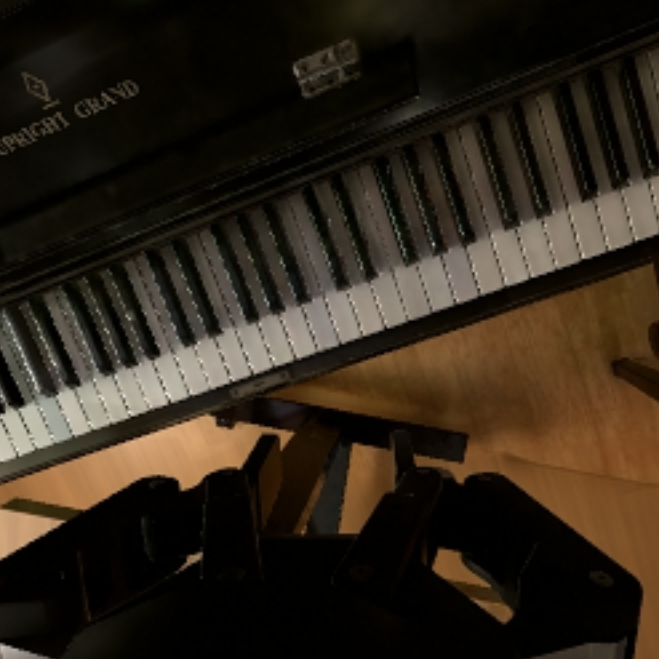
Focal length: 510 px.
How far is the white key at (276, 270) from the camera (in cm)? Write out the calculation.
Real span ≈ 14.4 cm
Endpoints: (255, 210), (307, 354)
Span in the image = sqrt((307 - 255)^2 + (354 - 210)^2) = 153 px
Depth = focal length * real span / span in the image = 510 * 14.4 / 153 = 48.0 cm
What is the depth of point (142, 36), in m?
0.31
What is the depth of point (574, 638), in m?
0.10
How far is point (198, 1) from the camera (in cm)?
30.3
